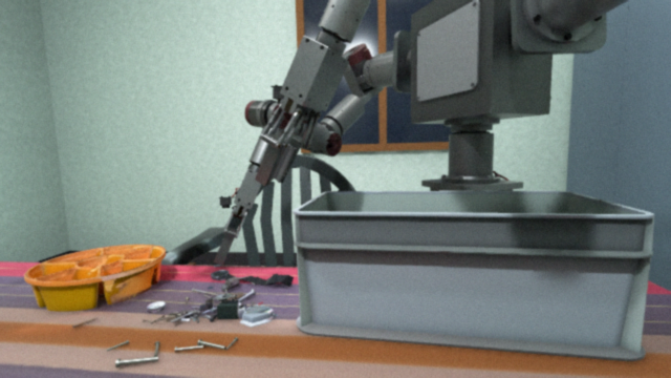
The depth of the spot at (583, 341) is 415 mm.
The depth of the dark grey wristwatch at (282, 279) is 622 mm.
The depth of the spot at (619, 142) is 1673 mm.
